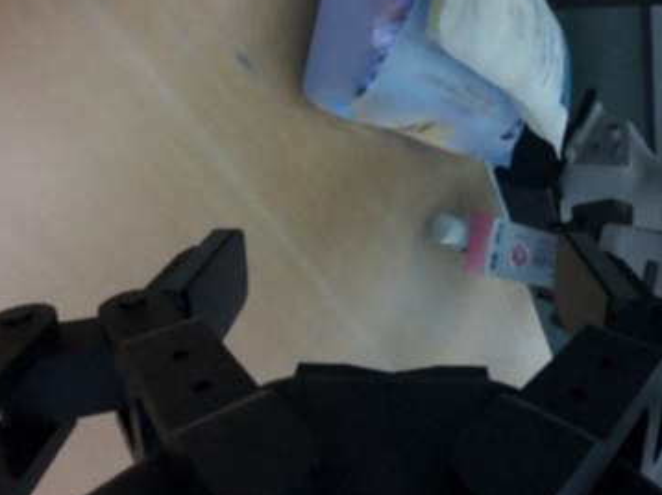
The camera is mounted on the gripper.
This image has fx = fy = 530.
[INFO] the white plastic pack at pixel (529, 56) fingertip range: 21.4 centimeters.
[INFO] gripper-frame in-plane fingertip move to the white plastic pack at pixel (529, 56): 7.6 centimeters to the right; 4.3 centimeters up.
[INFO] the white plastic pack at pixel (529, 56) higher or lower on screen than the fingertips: Higher.
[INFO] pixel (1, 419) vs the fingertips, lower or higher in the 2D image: Lower.
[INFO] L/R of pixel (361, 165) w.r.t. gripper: Left.
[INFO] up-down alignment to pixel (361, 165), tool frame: 4.5 centimeters down.
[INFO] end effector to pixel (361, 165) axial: 26.3 centimeters.
